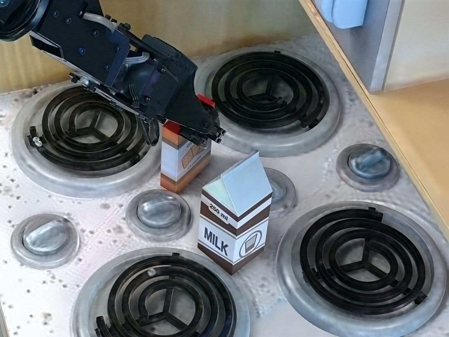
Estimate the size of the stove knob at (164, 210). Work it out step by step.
Physical size ~ 3.5 cm
Endpoints: (137, 210), (180, 210)
Apparent size = 180 - 137 = 43 px
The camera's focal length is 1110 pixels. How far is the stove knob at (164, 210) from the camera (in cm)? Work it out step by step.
Depth = focal length * physical size / apparent size = 1110 * 3.5 / 43 = 90.3 cm
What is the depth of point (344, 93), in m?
1.031
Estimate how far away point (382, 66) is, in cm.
66.6
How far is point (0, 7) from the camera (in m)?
0.656
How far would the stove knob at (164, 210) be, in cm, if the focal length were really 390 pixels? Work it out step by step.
Depth = focal length * physical size / apparent size = 390 * 3.5 / 43 = 31.7 cm
